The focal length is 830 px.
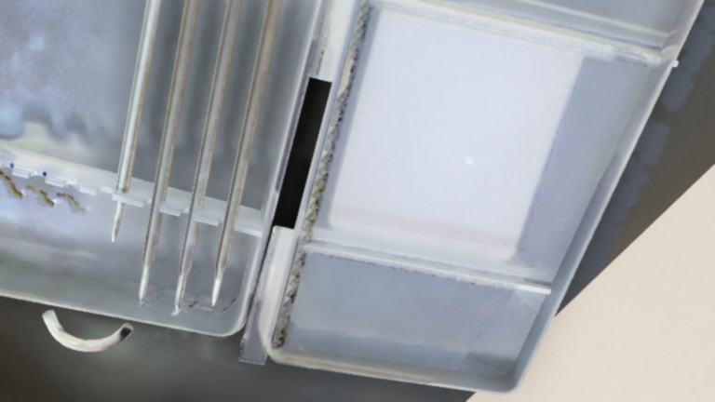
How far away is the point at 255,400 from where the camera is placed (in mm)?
218

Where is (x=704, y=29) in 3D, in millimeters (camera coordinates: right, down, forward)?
(78, -38, 187)

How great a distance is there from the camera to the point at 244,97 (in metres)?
0.188

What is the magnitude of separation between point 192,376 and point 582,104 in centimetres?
11.8

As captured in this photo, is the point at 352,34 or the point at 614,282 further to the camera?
the point at 614,282

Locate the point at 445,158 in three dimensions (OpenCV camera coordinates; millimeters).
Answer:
(20, -10, 190)

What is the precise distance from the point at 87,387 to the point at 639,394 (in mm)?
145

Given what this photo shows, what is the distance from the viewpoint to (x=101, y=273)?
7.94 inches

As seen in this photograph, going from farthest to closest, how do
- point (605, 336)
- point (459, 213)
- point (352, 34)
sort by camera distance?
point (605, 336), point (459, 213), point (352, 34)

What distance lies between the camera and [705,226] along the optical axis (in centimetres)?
20.5

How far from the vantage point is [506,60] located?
0.598ft

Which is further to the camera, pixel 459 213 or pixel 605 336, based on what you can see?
pixel 605 336

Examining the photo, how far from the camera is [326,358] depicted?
0.203 m

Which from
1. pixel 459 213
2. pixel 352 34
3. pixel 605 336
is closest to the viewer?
pixel 352 34

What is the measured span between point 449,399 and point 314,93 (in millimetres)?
89

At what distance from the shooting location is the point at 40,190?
0.637 ft

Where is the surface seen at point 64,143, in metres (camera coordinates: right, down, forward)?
(-0.067, -0.013, 0.191)

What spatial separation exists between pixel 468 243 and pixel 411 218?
1.5cm

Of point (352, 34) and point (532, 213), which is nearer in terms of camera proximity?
point (352, 34)

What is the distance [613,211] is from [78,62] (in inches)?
5.08

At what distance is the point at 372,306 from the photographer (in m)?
0.202

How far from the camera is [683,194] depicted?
0.202 meters

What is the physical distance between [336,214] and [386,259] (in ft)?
0.053
